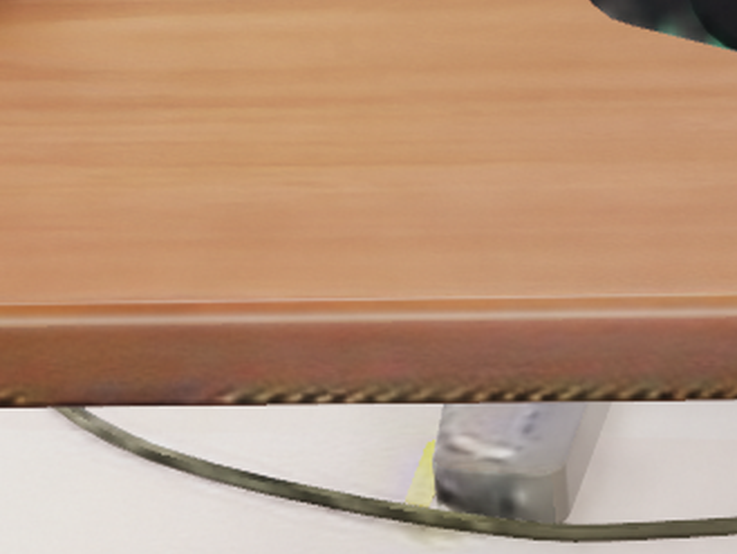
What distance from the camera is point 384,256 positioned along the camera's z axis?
115.6 centimetres

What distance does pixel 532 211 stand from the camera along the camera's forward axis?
1.168 metres

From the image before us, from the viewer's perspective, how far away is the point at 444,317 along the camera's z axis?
3.719ft

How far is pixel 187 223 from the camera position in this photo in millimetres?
1179

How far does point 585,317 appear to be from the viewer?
3.702 feet

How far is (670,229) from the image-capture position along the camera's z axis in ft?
3.788
